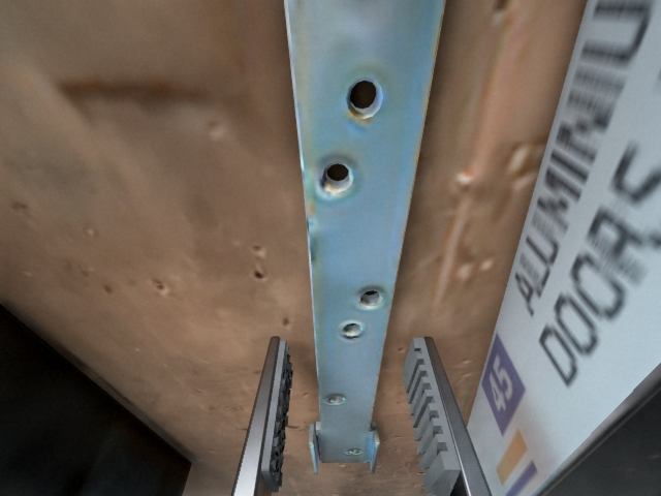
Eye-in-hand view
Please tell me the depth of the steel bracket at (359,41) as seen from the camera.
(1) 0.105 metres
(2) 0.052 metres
2

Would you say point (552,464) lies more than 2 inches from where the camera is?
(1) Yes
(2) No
1

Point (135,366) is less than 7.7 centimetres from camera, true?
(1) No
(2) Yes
1

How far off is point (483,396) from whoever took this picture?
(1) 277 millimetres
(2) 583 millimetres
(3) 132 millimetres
3

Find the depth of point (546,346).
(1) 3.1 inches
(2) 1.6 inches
1

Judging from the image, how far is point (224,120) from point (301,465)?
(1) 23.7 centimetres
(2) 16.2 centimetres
1

